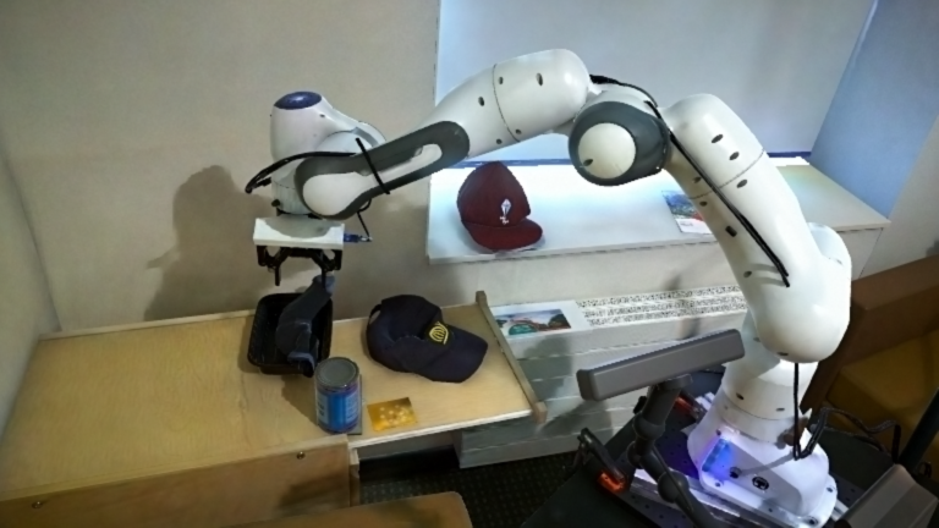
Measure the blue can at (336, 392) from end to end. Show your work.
Physical size ≈ 13.5 cm
Opposite edges: (336, 356), (336, 434)
Size in pixels = 434 - 356 = 78 px
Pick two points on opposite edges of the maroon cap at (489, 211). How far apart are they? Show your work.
Physical size ≈ 16.9 cm
Opposite edges: (463, 224), (526, 195)
Size in pixels = √((526 - 463)² + (224 - 195)²) = 69 px
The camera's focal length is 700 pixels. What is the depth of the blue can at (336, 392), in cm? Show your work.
Depth = focal length · physical size / size in pixels = 700 · 13.5 / 78 = 121.2 cm
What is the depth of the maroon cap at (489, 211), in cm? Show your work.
Depth = focal length · physical size / size in pixels = 700 · 16.9 / 69 = 171.4 cm
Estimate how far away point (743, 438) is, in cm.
102.2
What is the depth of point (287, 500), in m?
1.232
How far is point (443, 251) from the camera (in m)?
1.621
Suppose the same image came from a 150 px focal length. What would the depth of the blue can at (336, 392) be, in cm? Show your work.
Depth = focal length · physical size / size in pixels = 150 · 13.5 / 78 = 26.0 cm
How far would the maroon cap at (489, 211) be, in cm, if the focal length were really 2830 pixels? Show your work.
Depth = focal length · physical size / size in pixels = 2830 · 16.9 / 69 = 693.1 cm
